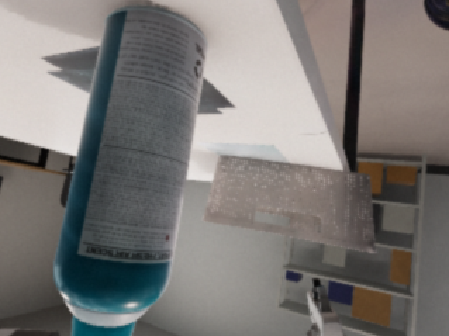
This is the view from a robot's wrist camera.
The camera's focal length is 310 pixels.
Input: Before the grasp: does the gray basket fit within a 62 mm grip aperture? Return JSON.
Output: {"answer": false}
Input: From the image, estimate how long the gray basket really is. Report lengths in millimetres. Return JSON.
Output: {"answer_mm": 287}
